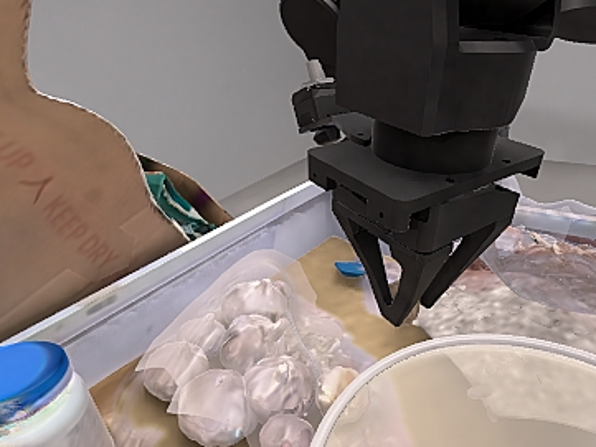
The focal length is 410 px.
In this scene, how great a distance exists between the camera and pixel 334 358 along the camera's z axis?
0.351 metres

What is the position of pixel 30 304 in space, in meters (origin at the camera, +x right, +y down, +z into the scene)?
(-0.170, 0.056, 0.296)

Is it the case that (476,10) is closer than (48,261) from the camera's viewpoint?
Yes

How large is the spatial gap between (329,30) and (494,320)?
0.534 meters

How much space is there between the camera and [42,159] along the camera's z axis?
0.280 meters

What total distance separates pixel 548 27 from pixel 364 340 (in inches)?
11.21

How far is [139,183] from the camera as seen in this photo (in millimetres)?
336

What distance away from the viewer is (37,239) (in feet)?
0.951

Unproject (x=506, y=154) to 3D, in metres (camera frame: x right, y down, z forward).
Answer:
(0.102, -0.033, 0.183)

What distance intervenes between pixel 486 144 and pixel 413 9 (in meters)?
0.062

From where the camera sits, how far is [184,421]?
0.276 m

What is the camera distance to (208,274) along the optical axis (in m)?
0.395

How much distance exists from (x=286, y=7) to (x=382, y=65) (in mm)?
579

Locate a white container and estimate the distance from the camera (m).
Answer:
(65,444), 0.237 m

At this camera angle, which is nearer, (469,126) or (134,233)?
(469,126)

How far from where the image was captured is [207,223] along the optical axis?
16.62 inches

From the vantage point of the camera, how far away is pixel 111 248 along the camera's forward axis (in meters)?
0.333

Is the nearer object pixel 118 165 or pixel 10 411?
pixel 10 411
